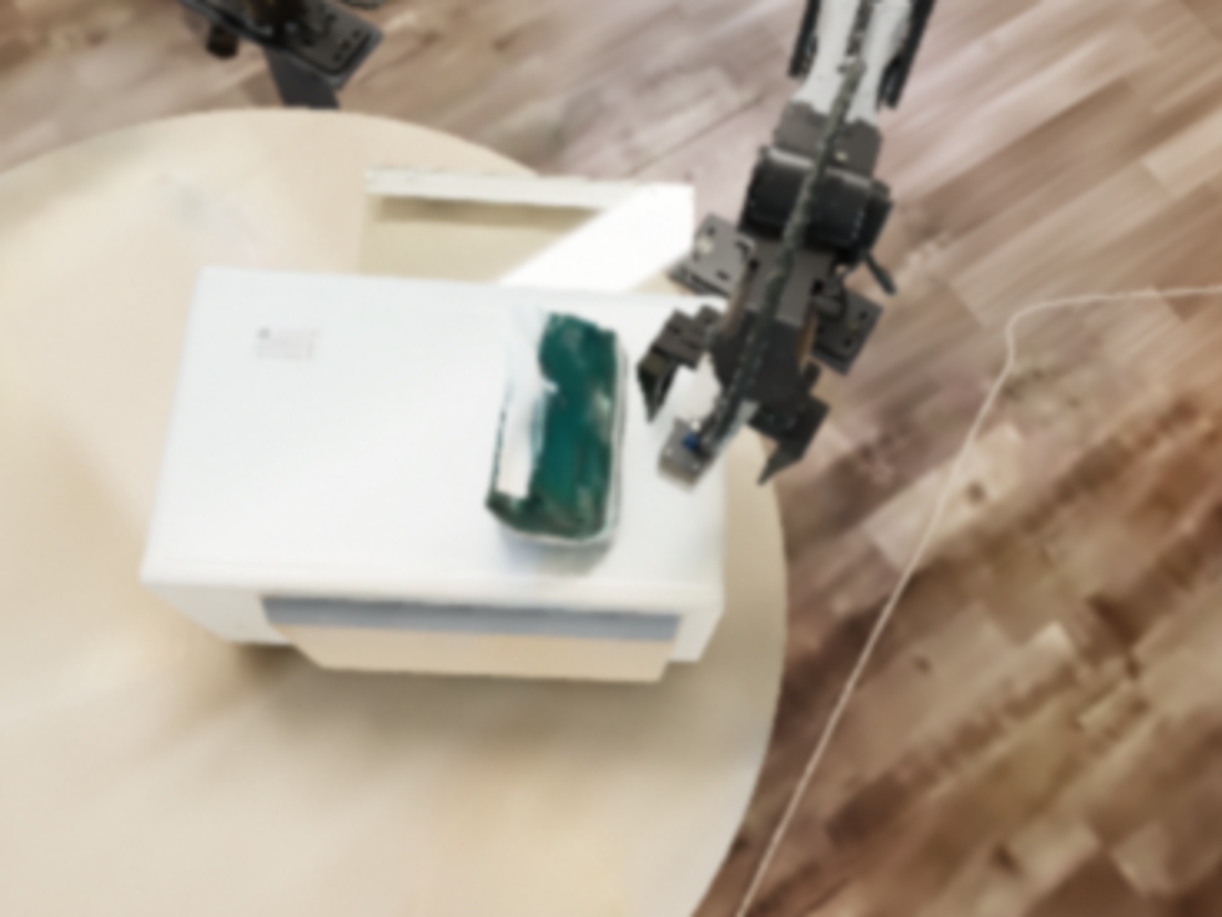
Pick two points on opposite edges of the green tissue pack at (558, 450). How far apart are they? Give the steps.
True size ~ 16.9 cm
Opposite edges: (551, 541), (571, 312)
Size in pixels = sqrt((571 - 551)**2 + (541 - 312)**2) = 230 px
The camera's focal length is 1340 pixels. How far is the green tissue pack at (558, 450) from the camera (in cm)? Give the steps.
Distance = focal length * true size / size in pixels = 1340 * 16.9 / 230 = 98.5 cm
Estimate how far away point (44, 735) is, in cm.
118.4
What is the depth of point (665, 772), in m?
1.221
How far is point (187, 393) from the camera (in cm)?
102.0
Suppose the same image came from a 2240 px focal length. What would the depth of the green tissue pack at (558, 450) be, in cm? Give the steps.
Distance = focal length * true size / size in pixels = 2240 * 16.9 / 230 = 164.6 cm
